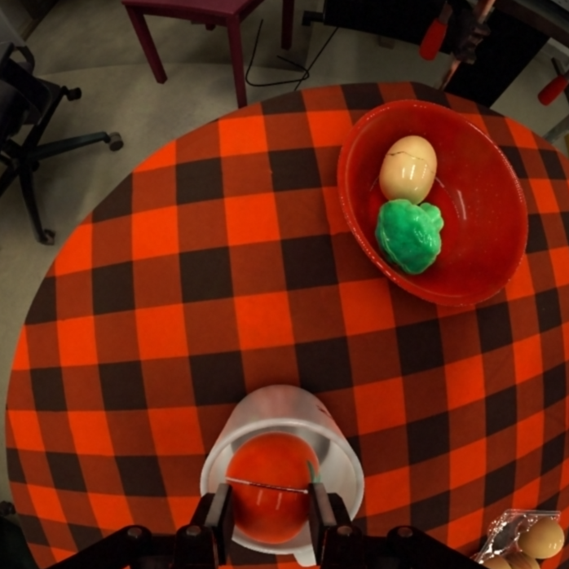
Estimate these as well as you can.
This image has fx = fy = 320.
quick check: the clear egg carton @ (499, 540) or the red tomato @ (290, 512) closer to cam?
the red tomato
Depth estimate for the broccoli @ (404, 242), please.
~8.4 in
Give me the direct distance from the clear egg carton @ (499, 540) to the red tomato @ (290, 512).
~11.6 in
